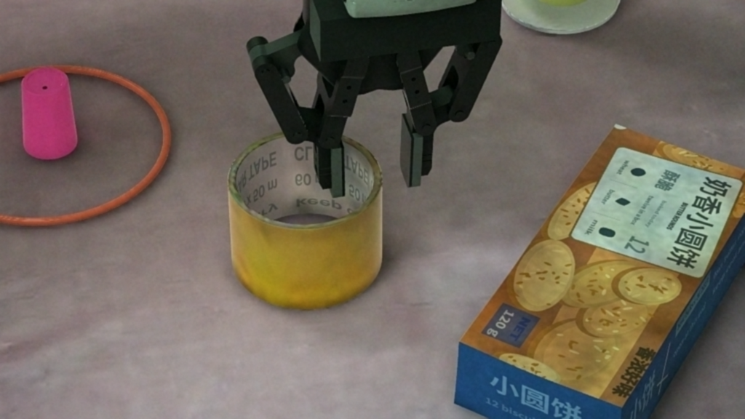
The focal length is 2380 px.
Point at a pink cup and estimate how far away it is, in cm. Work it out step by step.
Pixel: (60, 138)
Edges: (46, 67), (51, 159)
Span in the image = √((51 − 46)² + (159 − 67)²) = 92 px
Actual span ≈ 5.4 cm
Distance = focal length × actual span ÷ span in the image = 2380 × 5.4 ÷ 92 = 139.7 cm
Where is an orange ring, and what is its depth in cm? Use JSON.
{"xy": [151, 101], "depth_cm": 144.3}
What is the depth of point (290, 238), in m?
1.28
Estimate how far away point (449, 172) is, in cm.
140.0
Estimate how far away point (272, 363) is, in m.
1.28
